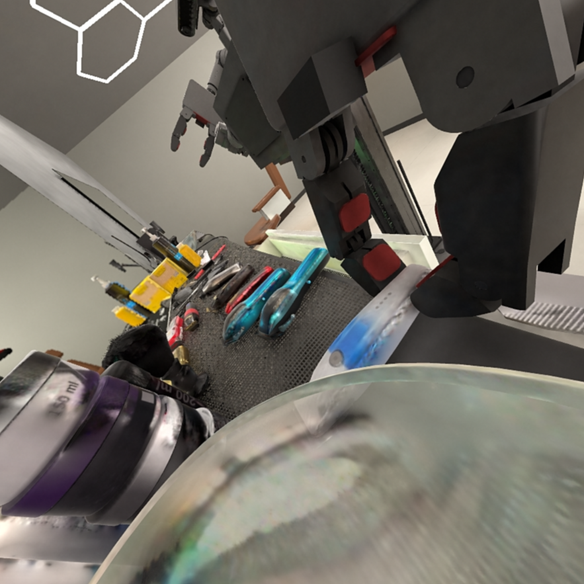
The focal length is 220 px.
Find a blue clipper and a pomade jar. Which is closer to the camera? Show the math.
Blue clipper: at (278, 317), depth ≈ 31.2 cm
Pomade jar: at (107, 473), depth ≈ 15.4 cm
Comparison: 15.4 < 31.2
Closer: pomade jar
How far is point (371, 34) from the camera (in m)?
0.091
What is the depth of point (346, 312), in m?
0.275
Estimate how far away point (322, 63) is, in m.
0.095
